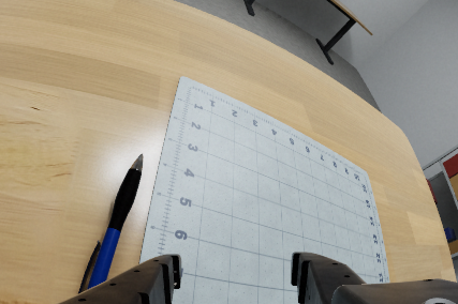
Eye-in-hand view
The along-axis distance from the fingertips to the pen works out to eight centimetres.
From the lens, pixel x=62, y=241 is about fourteen centimetres away.
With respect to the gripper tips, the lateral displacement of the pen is five centimetres to the left.
